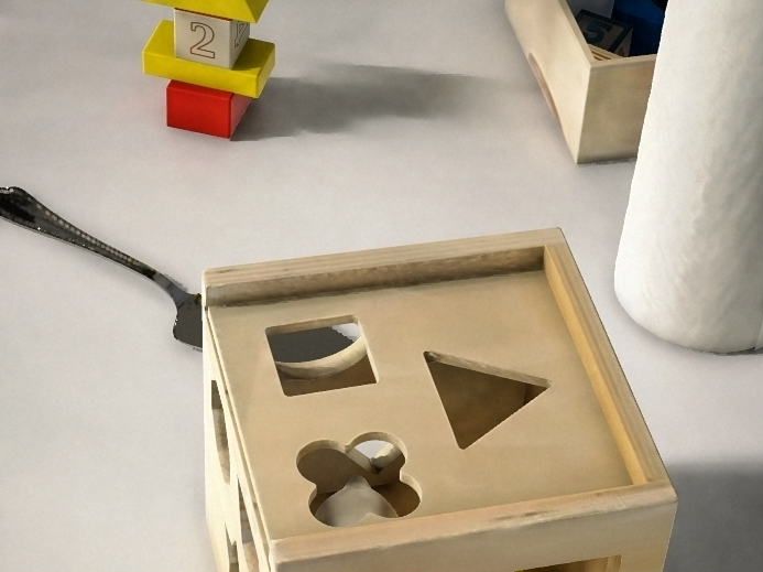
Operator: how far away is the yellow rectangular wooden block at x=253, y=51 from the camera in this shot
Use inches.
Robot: 39.9 in
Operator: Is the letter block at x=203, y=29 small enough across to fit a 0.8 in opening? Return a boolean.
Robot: false
